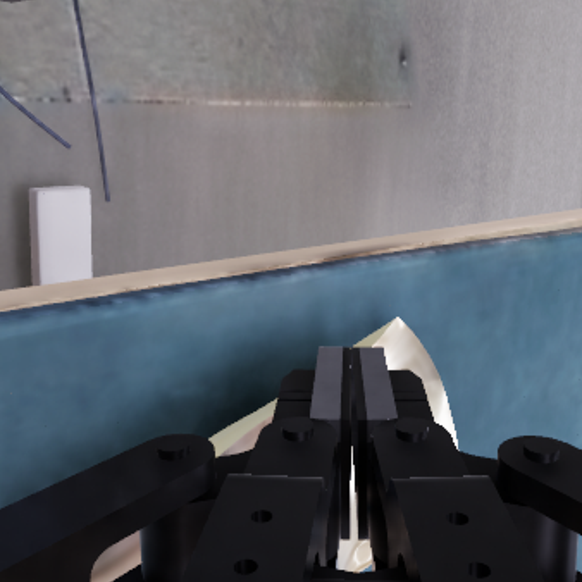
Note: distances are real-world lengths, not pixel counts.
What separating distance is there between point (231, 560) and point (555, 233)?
301 mm

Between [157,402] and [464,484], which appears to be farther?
[157,402]

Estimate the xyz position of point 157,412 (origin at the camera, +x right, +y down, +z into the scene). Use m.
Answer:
(-0.038, 0.035, 0.222)

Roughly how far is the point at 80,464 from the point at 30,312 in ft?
0.147

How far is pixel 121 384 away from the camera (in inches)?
8.34

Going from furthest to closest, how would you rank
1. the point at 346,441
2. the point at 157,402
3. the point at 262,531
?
the point at 157,402 > the point at 346,441 > the point at 262,531

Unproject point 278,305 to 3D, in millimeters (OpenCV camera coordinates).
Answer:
(-4, 4, 242)

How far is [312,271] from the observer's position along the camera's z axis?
251mm

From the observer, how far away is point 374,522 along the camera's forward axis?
11.8 centimetres

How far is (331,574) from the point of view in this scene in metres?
0.089

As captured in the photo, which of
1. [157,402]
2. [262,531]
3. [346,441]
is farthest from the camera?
[157,402]

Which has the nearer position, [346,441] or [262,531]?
[262,531]

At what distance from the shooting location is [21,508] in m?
0.100

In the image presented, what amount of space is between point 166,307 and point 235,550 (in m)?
0.139

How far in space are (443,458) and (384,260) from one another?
0.550ft

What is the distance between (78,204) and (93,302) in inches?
31.03

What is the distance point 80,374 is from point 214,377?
0.044 meters

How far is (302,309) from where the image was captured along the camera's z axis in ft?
0.819

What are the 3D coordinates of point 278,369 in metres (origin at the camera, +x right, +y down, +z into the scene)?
(-0.004, 0.025, 0.248)

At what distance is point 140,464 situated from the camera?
0.110 metres

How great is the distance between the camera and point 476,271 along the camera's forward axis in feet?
1.009

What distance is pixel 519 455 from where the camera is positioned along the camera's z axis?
0.359 ft
